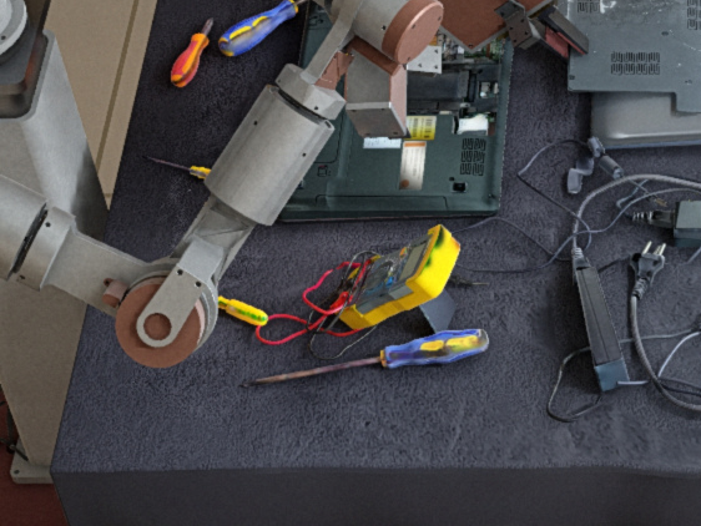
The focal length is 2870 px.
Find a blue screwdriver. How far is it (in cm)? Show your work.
Position in the image: (418, 355)
Edges: (242, 387), (487, 338)
Size in pixels = sqrt((487 - 242)^2 + (387 - 338)^2) = 250 px
Physical size ≈ 24.7 cm
Distance = focal length * physical size / size in pixels = 2870 * 24.7 / 250 = 283.6 cm
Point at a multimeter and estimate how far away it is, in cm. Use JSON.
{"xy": [391, 291], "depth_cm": 279.0}
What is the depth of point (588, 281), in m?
2.823
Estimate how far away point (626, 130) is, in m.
2.990
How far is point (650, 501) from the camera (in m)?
2.731
